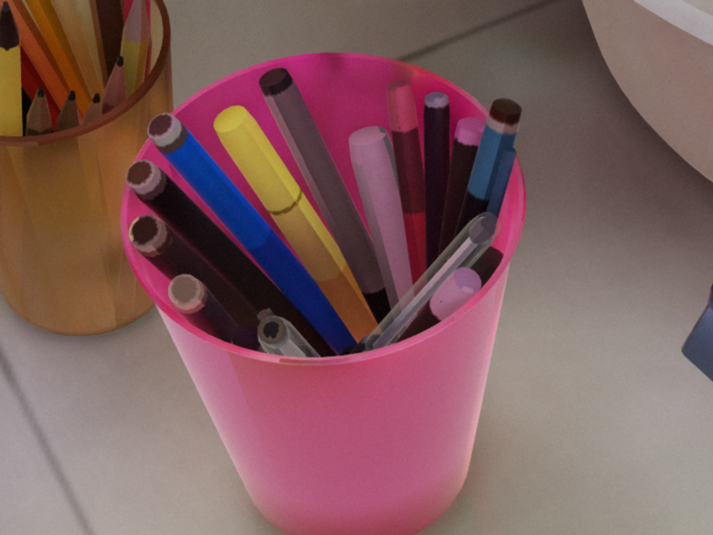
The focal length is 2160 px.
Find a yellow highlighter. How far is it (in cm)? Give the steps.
Pixel: (254, 147)
Edge pixels: (282, 232), (315, 210)
Apparent size = sqrt((315 - 282)^2 + (232 - 210)^2) = 40 px
Physical size: about 1.2 cm
Depth = focal length * physical size / apparent size = 2160 * 1.2 / 40 = 64.8 cm
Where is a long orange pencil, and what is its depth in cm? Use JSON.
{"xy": [58, 45], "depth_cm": 72.7}
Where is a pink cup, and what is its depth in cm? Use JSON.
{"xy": [302, 430], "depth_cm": 63.0}
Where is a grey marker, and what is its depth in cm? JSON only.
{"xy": [300, 136], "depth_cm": 65.9}
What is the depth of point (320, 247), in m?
0.686
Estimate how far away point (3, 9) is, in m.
0.609
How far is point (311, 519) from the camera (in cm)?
68.9
